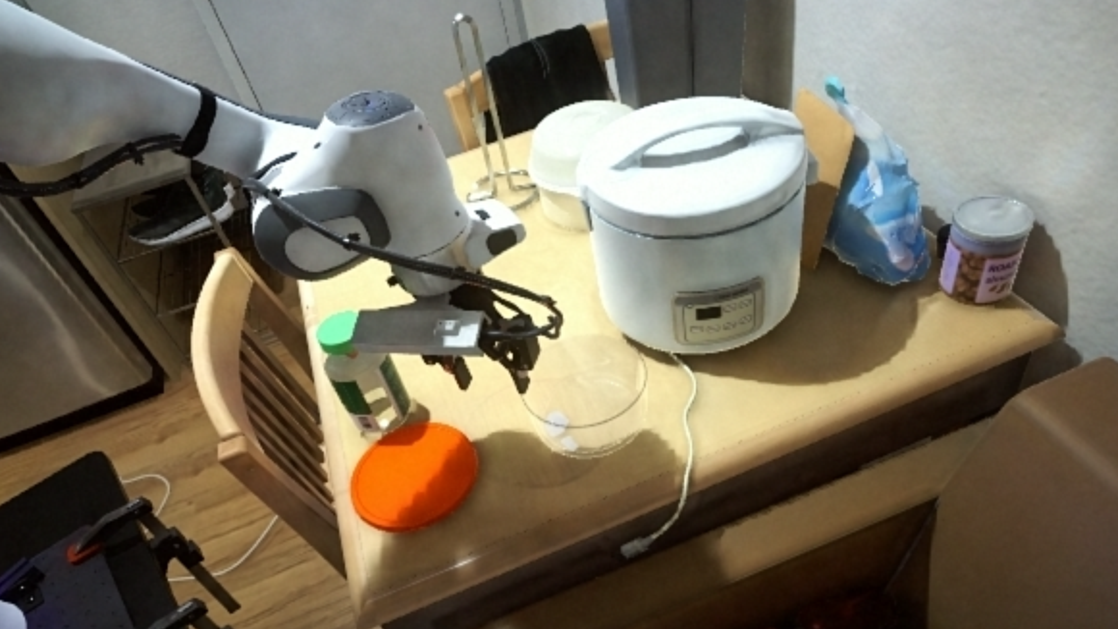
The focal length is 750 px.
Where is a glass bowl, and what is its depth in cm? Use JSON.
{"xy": [573, 381], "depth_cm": 96.9}
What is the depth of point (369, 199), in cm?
62.6
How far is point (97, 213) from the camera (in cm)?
222.6
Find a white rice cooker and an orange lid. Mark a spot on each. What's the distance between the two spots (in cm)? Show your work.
White rice cooker: at (671, 261), depth: about 84.7 cm
Orange lid: at (444, 475), depth: about 89.5 cm
Offset in the image plane: about 36.2 cm
Depth offset = 89.5 - 84.7 = 4.8 cm
Distance = sqrt(offset in the image plane^2 + depth offset^2) = sqrt(36.2^2 + 4.8^2) = 36.5 cm
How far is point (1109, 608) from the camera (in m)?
0.692
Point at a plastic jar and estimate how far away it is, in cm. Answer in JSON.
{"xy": [974, 273], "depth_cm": 91.9}
